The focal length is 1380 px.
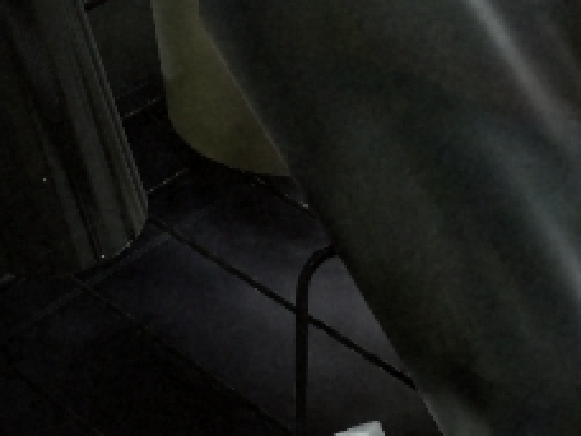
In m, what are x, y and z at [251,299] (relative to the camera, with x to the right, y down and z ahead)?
(-0.011, 0.022, 0.379)

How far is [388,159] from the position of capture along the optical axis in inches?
9.04

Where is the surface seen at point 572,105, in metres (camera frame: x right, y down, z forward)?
(0.046, -0.019, 0.224)

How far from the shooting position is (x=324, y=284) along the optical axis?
380mm

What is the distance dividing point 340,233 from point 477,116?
0.115 feet

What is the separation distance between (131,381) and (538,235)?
17.0 centimetres

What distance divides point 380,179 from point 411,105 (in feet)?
0.044

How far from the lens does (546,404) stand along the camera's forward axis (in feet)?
0.689

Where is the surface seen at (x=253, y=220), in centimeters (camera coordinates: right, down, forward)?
(-1.0, 0.1, 40.6)

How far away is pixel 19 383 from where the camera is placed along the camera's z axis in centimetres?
36.6

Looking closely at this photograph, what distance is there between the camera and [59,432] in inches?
13.79

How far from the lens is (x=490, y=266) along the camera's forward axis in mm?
218

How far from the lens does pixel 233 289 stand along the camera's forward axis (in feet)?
1.257

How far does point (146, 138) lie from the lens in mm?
410

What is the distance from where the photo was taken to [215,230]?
404 millimetres
